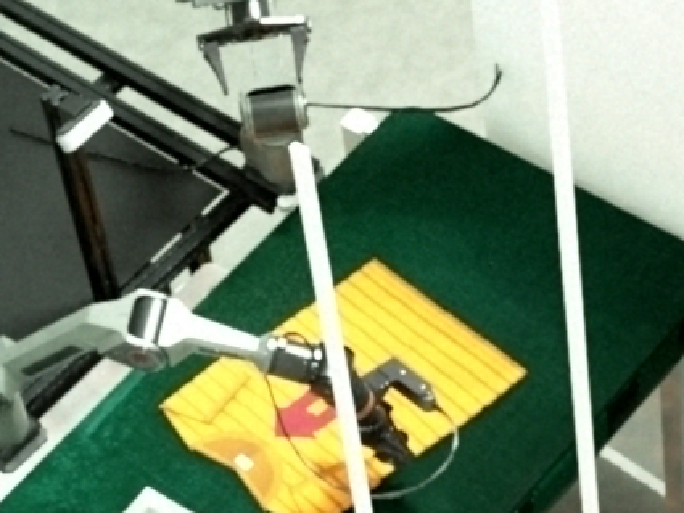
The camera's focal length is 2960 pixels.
Relative to the camera, the spot at (427, 311) sits at a depth of 4.35 meters.
The spot at (298, 307) sits 4.39 meters from the camera.
From the look of it, the spot at (504, 444) is 4.19 meters from the camera.
Measured from the camera, the spot at (103, 235) is 4.30 meters away.
